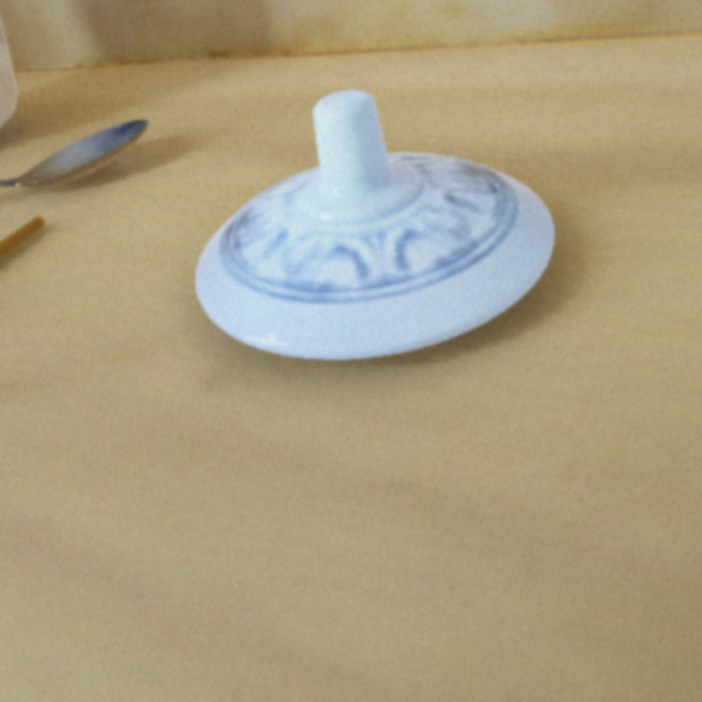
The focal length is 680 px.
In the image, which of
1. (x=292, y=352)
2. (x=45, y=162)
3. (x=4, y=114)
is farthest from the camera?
(x=4, y=114)

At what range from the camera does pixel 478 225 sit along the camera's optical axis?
0.148 meters

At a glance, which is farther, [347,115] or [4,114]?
[4,114]

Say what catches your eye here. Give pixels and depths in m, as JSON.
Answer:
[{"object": "white patterned mug lid", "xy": [304, 265], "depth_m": 0.145}, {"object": "steel spoon", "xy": [60, 165], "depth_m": 0.263}]

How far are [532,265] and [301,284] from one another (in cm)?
4.9

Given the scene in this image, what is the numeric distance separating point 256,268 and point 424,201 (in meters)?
0.041

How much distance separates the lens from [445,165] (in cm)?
16.9

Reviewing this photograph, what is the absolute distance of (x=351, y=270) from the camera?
0.462 feet

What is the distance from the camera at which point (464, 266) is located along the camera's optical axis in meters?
0.140

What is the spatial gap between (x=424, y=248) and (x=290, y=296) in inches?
1.18

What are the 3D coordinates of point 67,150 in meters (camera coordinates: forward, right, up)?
(0.267, -0.117, 0.083)

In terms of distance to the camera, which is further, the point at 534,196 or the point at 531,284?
the point at 534,196

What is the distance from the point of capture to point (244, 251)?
6.15 inches

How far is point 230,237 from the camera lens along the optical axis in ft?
0.540

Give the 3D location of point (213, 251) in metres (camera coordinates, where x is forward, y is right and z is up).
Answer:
(0.166, -0.034, 0.025)

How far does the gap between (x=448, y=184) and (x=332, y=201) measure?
29mm

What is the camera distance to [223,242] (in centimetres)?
16.5

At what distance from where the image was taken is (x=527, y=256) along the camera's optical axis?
14.6cm
